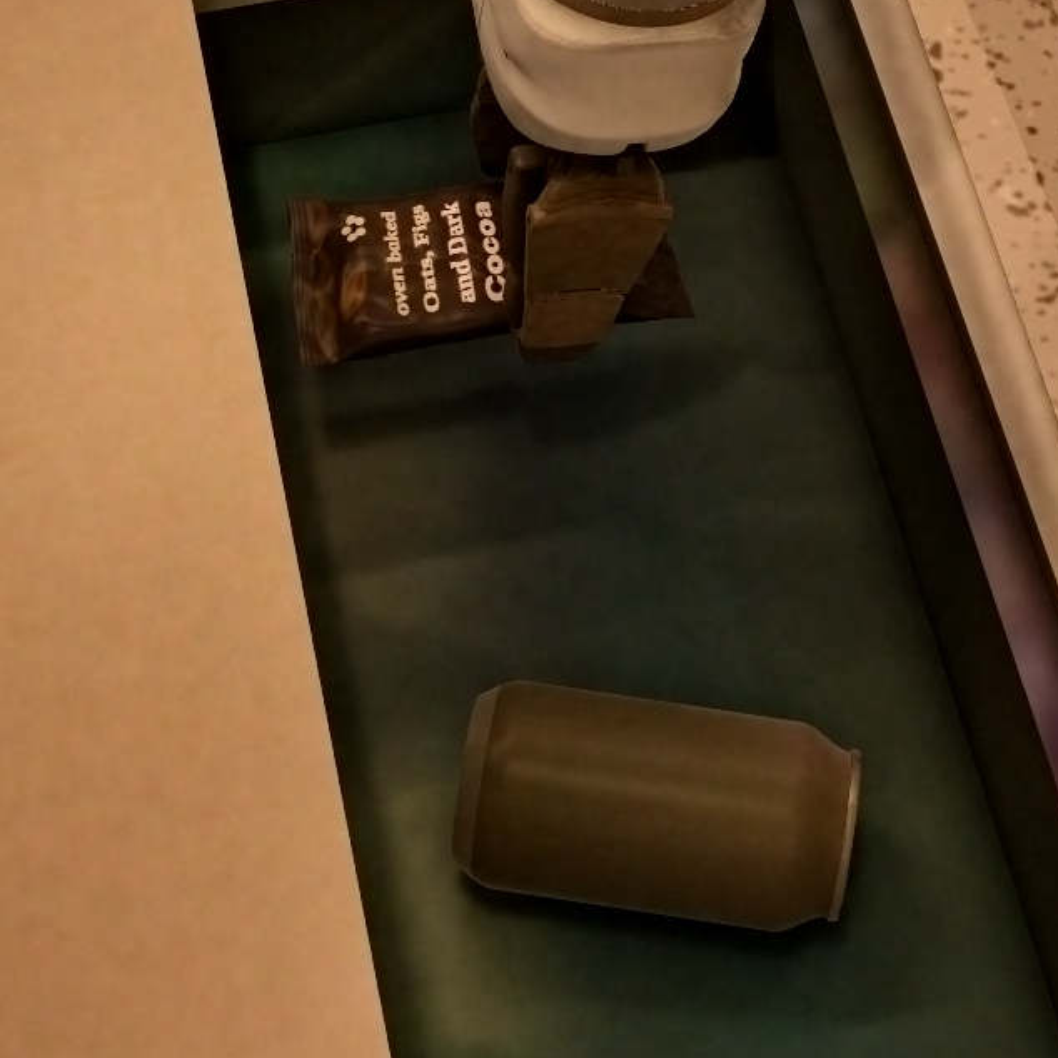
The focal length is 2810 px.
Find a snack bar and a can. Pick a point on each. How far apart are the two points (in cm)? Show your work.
Snack bar: pixel (396, 271), depth ≈ 92.2 cm
Can: pixel (761, 823), depth ≈ 85.3 cm
Gap across the image ≈ 20.8 cm
Depth gap = 92.2 − 85.3 = 6.9 cm
Distance = √(gap across the image² + depth gap²) = √(20.8² + 6.9²) = 21.9 cm
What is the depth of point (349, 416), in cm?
98.6
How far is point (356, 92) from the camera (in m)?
1.024
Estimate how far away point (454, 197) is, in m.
0.938
